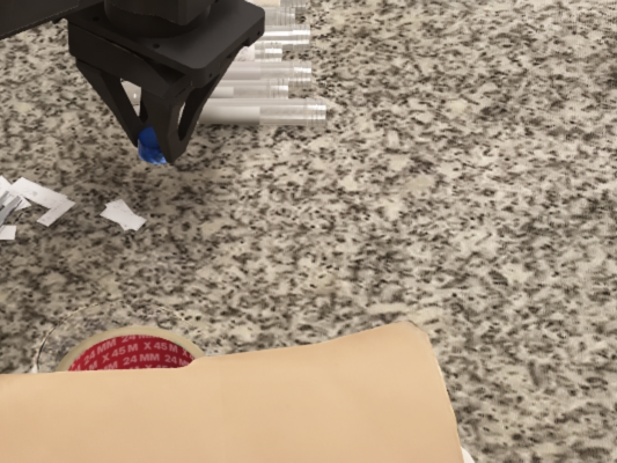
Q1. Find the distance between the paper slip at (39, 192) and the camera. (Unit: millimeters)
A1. 1230

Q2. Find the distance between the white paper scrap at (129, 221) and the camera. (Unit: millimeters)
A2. 1213

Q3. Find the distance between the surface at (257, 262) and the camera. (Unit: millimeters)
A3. 1194

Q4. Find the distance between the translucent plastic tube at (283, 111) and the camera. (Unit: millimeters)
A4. 1268

